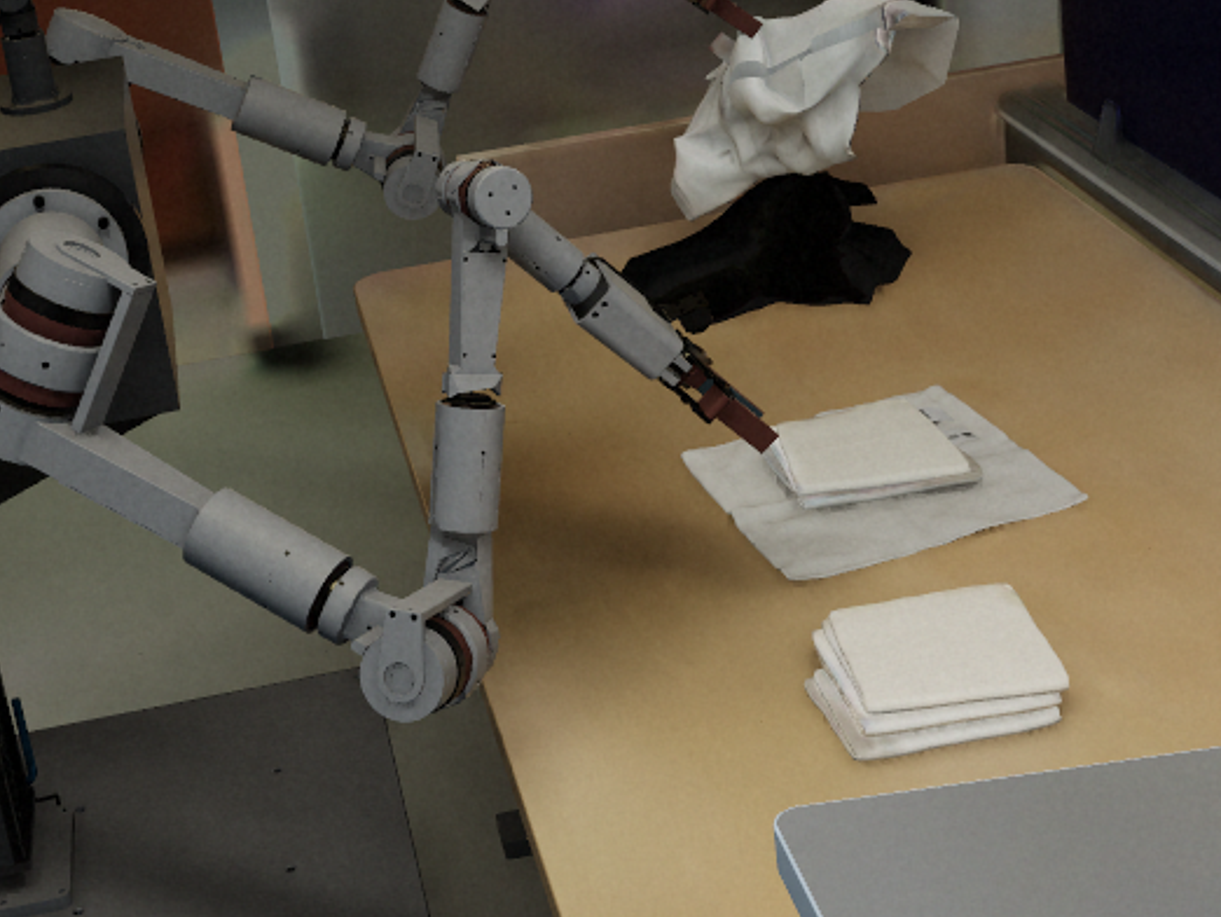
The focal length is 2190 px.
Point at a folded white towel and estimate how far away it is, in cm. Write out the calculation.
Pixel: (915, 660)
Opposite edges: (839, 661), (1042, 636)
Apparent size = √((1042 − 839)² + (661 − 636)²) = 205 px
Real size ≈ 16.3 cm
Distance from the camera = focal length × real size ÷ apparent size = 2190 × 16.3 ÷ 205 = 174.1 cm
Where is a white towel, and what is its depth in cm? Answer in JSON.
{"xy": [875, 536], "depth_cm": 201.7}
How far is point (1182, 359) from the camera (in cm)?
228.8
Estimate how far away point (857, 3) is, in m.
2.426
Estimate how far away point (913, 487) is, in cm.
207.1
